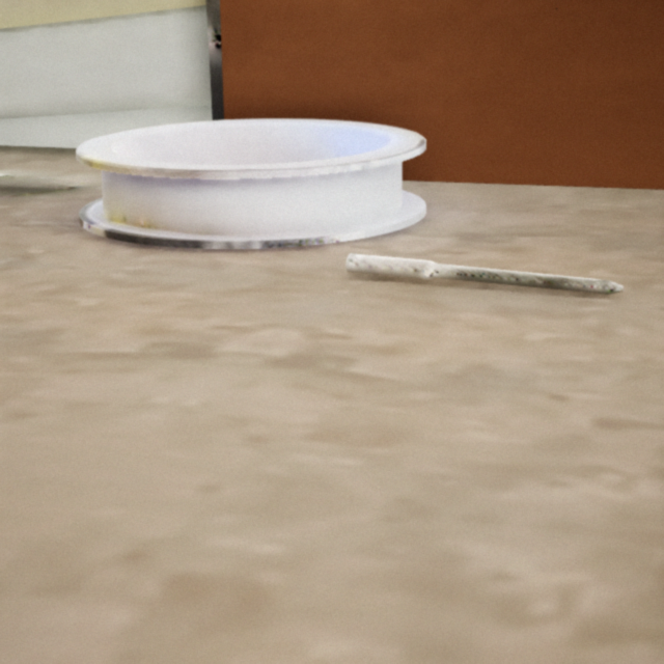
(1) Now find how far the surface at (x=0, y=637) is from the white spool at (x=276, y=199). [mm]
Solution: That's roughly 179 mm.
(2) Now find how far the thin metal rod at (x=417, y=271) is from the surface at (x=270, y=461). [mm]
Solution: That's roughly 104 mm.
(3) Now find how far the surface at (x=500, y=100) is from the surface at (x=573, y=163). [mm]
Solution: That's roughly 23 mm.
